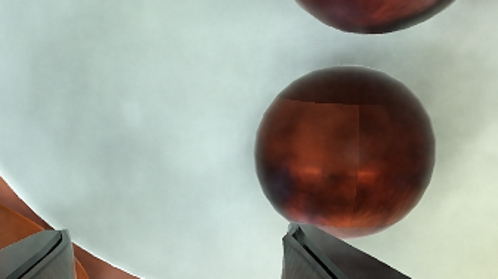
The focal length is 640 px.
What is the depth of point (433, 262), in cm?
19.6
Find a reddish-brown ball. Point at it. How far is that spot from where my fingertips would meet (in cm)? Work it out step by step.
Where the fingertips would meet: pixel (183, 272), depth: about 10.2 cm
Reddish-brown ball: pixel (343, 132), depth: about 14.9 cm
Ahead = object depth - fingertip depth = 14.9 - 10.2 = 4.7 cm
Right of the fingertips: about 3.6 cm
Down from the fingertips: about -3.0 cm
Straight-line distance = sqrt(ahead^2 + right^2 + down^2) = sqrt(4.7^2 + 3.6^2 + (-3.0)^2) = 6.6 cm
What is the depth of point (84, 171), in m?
0.175
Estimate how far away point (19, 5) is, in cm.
13.8
